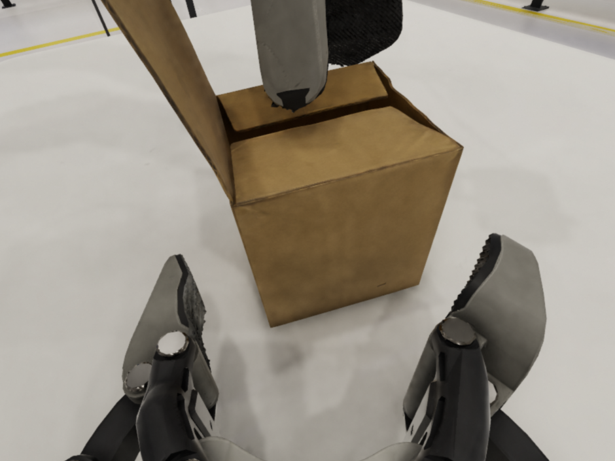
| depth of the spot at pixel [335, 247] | 132 mm. |
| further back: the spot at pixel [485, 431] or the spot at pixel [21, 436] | The spot at pixel [21, 436]. |
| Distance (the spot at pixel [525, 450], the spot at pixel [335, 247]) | 82 mm. |
